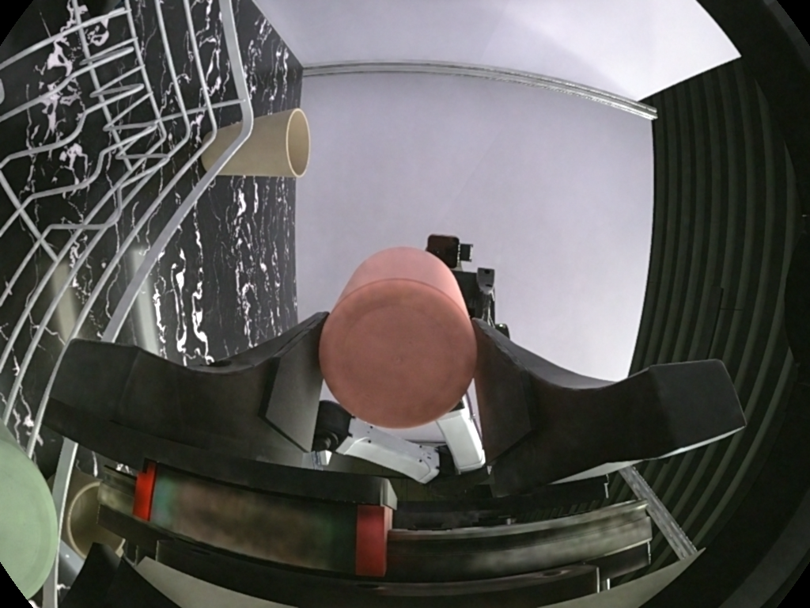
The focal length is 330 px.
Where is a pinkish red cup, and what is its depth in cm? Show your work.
Position in the image: (411, 370)
Edge pixels: (320, 365), (468, 315)
Span in pixels = √((468 - 320)² + (365 - 315)²) = 156 px
Physical span ≈ 5.8 cm
Distance = focal length × physical span / span in pixels = 330 × 5.8 / 156 = 12.3 cm
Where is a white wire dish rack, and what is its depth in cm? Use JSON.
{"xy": [134, 288], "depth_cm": 14.1}
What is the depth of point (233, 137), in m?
0.32
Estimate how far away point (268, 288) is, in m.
0.60
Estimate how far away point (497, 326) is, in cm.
44.4
